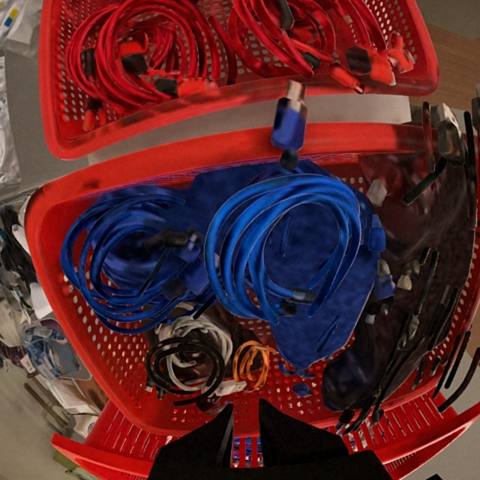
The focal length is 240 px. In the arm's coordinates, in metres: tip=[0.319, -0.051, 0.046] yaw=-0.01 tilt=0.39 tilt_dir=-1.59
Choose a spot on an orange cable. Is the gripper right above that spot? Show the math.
Orange cable: pixel (251, 355)
Where the gripper would land: (245, 361)
Error right in the picture ≈ 0.004 m
Error up in the picture ≈ 0.011 m
Picture right, in the arm's axes = (cos(yaw), sin(yaw)) = (cos(-0.01), sin(-0.01)) = (1.000, -0.010)
Picture up, in the arm's axes = (-sin(yaw), cos(yaw)) = (0.010, 1.000)
Move = error right × picture right + error up × picture up = 0.004 × (1.000, -0.010) + 0.011 × (0.010, 1.000) = (0.004, 0.011) m
Target = tip + move = (0.319, -0.051) + (0.004, 0.011) = (0.323, -0.040) m
Length of the move = √(0.004² + 0.011²) = 0.012 m
Lined up (within 0.02 m)? 0.012 < 0.02, so yes
